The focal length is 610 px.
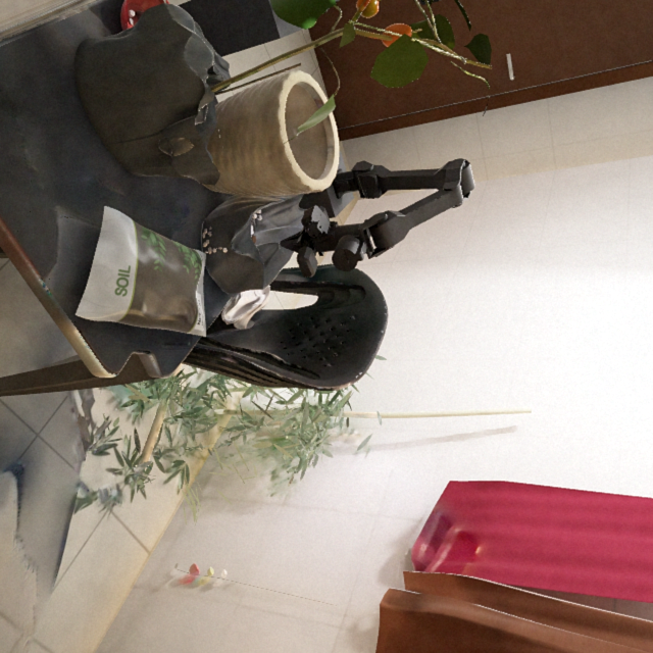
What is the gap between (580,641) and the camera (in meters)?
1.362

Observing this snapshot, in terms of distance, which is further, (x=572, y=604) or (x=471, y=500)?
(x=471, y=500)

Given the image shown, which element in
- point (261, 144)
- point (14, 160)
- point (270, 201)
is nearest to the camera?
point (14, 160)

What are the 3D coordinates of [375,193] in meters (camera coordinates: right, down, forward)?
(0.128, -0.345, 1.579)

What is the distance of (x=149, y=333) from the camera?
4.271 ft

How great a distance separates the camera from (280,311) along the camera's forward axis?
1.629 metres

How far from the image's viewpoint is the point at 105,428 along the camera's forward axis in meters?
2.020

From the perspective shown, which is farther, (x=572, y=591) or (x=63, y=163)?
(x=572, y=591)

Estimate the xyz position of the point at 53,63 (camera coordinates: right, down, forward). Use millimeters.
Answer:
(-500, -482, 1118)

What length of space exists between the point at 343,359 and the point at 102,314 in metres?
0.564

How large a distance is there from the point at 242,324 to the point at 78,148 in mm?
612

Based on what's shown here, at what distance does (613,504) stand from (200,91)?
1.508 m

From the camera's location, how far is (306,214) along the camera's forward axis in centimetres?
135.1

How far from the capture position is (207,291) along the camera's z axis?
1.471 meters

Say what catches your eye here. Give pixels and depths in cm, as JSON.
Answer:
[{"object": "green bamboo plant", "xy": [158, 384], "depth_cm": 211.3}]

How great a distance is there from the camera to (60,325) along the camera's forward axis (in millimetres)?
1143

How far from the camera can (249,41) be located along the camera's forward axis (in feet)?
4.854

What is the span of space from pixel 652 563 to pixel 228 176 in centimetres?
139.6
